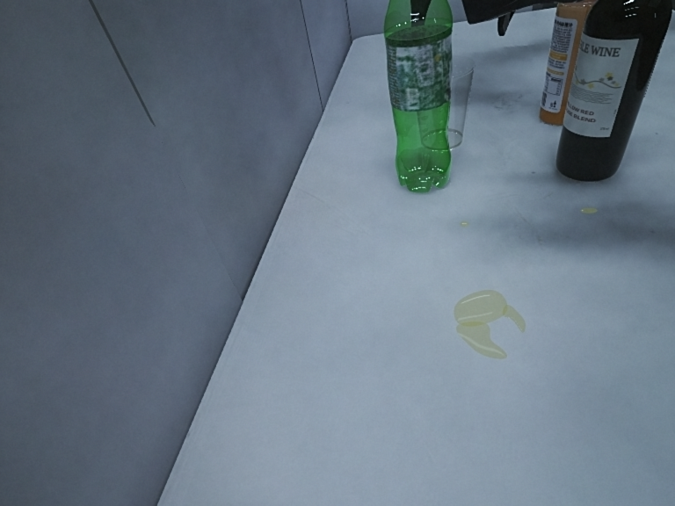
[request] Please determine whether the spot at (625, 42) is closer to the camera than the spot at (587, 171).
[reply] yes
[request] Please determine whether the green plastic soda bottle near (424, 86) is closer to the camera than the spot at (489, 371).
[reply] no
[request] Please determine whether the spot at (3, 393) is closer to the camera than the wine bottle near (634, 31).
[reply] yes
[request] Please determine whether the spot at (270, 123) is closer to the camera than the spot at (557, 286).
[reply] no
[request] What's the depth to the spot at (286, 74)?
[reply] 19.6in
